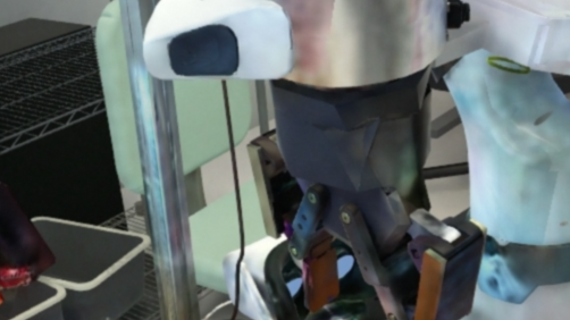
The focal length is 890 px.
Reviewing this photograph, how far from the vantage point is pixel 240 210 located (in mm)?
874

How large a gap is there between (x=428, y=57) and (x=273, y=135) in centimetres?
13.2

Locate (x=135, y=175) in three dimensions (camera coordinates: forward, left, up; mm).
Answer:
(1805, 305, -31)

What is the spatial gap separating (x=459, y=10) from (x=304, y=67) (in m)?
0.073

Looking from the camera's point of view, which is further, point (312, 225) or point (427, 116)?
point (312, 225)

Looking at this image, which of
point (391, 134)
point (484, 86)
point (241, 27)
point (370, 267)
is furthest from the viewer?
point (484, 86)

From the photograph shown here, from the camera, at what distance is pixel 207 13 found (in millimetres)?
365

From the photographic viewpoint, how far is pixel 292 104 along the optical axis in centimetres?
38.6

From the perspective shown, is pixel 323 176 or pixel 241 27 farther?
pixel 323 176

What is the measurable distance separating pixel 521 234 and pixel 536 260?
24 millimetres

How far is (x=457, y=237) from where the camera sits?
0.397 m

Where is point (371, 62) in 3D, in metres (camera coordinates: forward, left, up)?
(0.355, -0.035, 0.039)

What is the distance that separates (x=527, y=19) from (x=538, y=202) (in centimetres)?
35.5

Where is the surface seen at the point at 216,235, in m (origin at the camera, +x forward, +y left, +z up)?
(1.826, 0.142, -0.156)

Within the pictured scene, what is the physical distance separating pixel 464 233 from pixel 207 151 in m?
1.605

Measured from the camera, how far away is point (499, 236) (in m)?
0.752

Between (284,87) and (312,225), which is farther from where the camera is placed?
(312,225)

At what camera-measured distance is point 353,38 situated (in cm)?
34.9

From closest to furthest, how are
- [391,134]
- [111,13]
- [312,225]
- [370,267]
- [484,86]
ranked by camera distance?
[391,134] < [370,267] < [312,225] < [484,86] < [111,13]

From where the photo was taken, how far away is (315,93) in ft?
1.250

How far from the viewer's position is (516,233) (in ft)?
2.430

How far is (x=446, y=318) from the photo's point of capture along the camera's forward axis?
16.45 inches

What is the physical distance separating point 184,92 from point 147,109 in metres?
1.072
